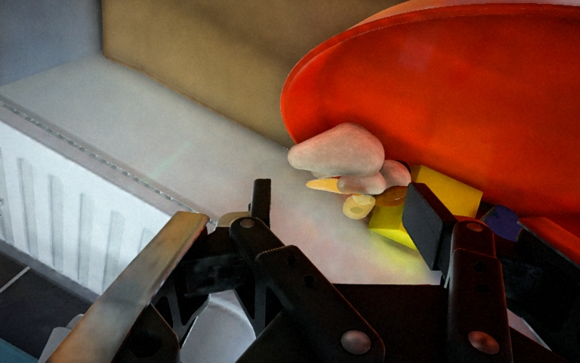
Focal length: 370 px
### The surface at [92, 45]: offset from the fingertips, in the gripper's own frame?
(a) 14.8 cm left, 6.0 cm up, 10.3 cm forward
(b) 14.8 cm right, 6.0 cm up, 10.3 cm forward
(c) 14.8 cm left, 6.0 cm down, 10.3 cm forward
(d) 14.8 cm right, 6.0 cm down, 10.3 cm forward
a

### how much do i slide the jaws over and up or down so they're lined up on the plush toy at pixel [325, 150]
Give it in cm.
0.3 cm left, 1.4 cm up

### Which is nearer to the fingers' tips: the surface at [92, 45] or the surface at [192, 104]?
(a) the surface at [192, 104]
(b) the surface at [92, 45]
a

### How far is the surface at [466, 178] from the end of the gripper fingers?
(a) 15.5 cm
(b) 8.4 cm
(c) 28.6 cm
b

